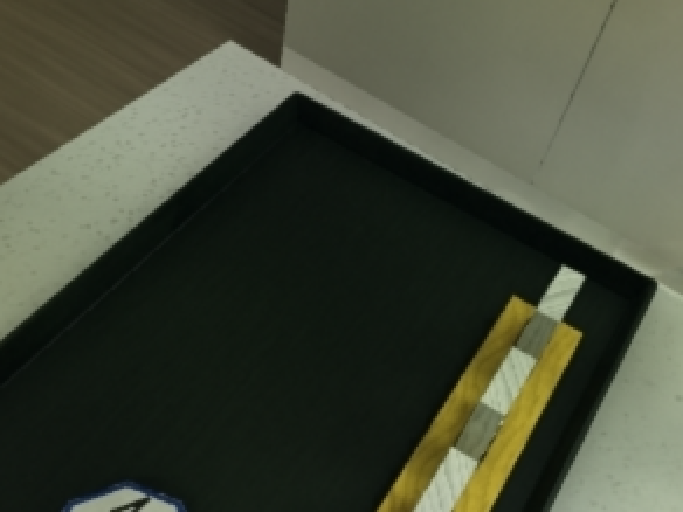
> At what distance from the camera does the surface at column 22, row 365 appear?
38.1cm
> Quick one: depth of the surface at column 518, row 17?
151.1cm
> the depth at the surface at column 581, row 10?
143.4cm
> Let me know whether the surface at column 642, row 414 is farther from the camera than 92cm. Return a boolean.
false
